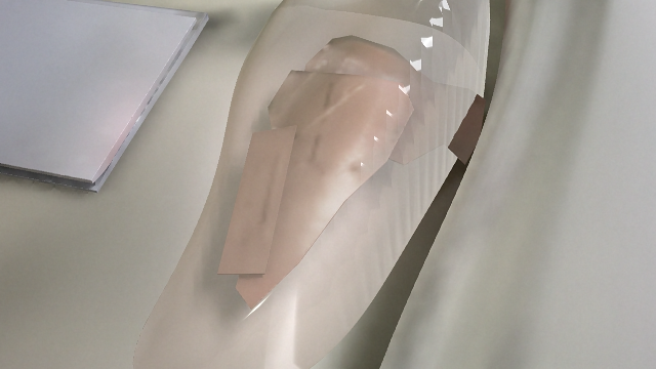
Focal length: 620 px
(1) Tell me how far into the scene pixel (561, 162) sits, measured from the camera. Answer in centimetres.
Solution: 22.1
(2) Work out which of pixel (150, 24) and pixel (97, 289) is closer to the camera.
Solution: pixel (97, 289)
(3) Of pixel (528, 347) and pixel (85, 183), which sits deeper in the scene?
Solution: pixel (85, 183)
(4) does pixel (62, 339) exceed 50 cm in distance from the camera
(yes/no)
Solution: no
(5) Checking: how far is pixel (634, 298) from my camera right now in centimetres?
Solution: 16.8
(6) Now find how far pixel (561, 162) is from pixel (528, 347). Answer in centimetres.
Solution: 7.2
